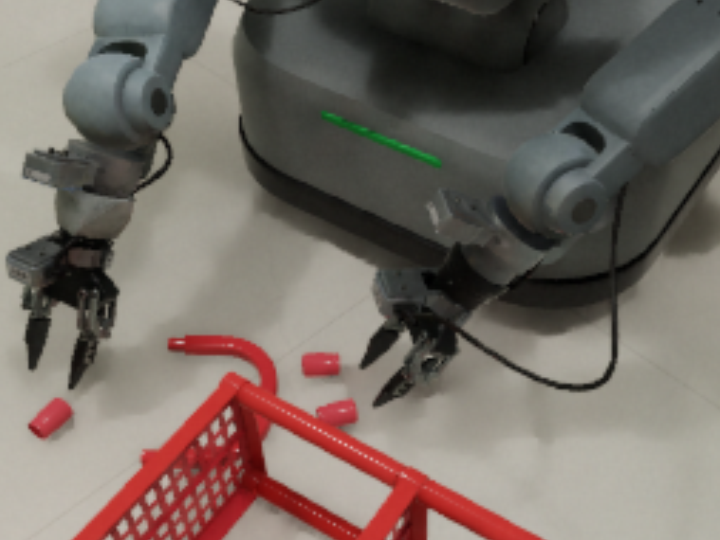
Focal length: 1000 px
depth from camera for the spot at pixel <599, 78>
(in cm)
Answer:
91.6 cm.
Find how much deeper the spot at pixel <382, 223> is than the spot at pixel <64, 177> in this image. (in cm)
Answer:
23.2 cm.
How far is it from the spot at pixel <382, 223> over to the spot at pixel <64, 177> (cm)?
Answer:
38.2 cm.
What is the distance between the spot at pixel <414, 83> and the spot at pixel <542, 271>, measured point to point (cm)?
Answer:
25.1 cm.
Tell me the distance from the viewpoint to the spot at pixel <414, 83>. (in cm)
Answer:
110.4 cm.
So how far away from us is the spot at pixel <348, 21> in this picture (cm)?
Answer:
118.4 cm.
What's the depth of the spot at pixel <542, 271> in this frame (cm)?
Answer:
111.1 cm.
